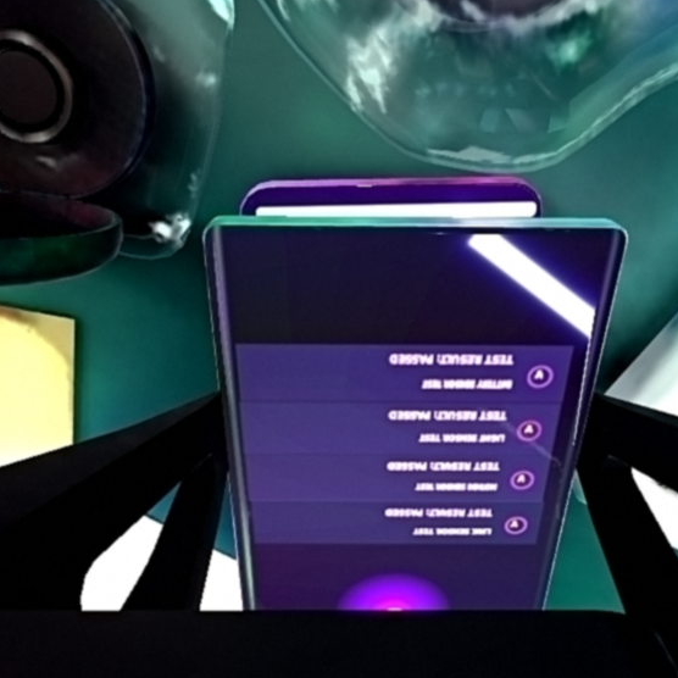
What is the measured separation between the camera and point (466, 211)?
0.450ft

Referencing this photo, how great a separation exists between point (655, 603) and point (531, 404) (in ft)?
0.126

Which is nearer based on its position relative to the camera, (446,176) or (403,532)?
(403,532)

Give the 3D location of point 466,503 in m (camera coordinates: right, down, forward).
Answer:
(0.027, 0.035, 0.120)

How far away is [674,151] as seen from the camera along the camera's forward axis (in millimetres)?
158

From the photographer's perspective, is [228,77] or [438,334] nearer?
[438,334]

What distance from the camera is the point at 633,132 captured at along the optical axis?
6.16 inches

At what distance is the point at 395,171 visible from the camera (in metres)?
0.162

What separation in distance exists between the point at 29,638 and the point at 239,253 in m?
0.069

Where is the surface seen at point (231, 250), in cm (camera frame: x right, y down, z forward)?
(-1.8, -1.5, 9.7)

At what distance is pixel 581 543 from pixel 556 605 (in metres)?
0.037

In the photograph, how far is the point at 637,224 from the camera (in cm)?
16.8

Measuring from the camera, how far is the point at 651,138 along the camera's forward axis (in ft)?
0.515

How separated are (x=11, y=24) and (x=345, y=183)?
85 millimetres

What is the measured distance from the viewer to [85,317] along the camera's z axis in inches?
7.22

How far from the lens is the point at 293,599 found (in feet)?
0.436

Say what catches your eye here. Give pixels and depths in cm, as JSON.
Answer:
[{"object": "smartphone", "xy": [333, 346], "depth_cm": 10.5}]

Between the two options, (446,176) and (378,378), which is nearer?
(378,378)
